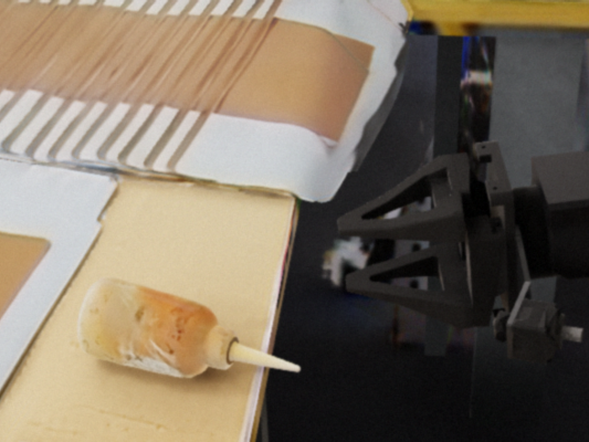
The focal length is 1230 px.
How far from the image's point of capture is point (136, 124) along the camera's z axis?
4.006ft

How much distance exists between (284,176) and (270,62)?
0.228 metres

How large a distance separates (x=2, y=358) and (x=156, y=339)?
0.135 metres

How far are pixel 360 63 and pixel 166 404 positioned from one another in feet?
1.827

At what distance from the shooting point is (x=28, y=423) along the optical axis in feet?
2.926

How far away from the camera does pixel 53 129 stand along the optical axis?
121.7 centimetres

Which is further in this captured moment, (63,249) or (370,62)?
(370,62)

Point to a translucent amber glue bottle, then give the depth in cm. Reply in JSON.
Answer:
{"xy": [180, 347], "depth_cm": 88.9}

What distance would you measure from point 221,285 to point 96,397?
15.8 centimetres

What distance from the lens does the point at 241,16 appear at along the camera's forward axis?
4.653 feet

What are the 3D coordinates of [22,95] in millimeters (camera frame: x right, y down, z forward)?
(-283, -130, 1275)

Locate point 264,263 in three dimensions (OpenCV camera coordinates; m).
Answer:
(-0.025, 0.036, 1.043)

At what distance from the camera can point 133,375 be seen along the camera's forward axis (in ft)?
3.058

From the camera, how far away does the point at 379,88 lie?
1.311 m

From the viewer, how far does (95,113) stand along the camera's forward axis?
4.075ft

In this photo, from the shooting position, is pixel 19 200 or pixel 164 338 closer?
pixel 164 338

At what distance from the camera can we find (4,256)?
1.051 meters

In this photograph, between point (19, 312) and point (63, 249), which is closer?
point (19, 312)
